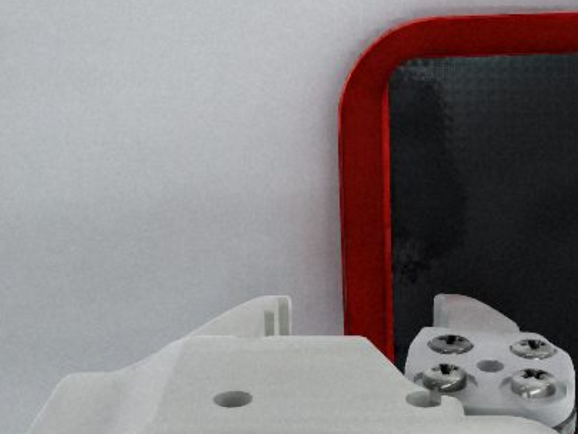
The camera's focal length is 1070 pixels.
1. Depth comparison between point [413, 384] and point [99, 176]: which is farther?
Point [99, 176]
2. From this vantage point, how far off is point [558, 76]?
21.5 centimeters
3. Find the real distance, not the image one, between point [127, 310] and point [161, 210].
2.4 centimeters
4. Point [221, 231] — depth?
23.2 centimeters
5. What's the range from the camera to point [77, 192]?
23.1 centimeters
